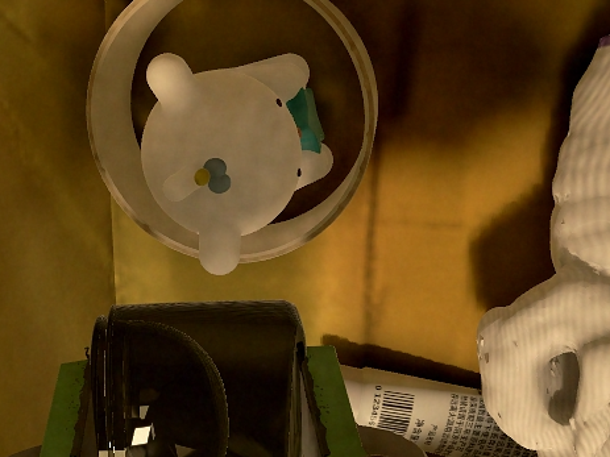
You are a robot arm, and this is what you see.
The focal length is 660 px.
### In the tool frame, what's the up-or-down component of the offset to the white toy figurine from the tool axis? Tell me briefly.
5.6cm up.

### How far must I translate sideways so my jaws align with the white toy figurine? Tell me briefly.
Something like 0.6cm to the right.

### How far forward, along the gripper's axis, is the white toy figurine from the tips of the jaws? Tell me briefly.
Something like 2.4cm.

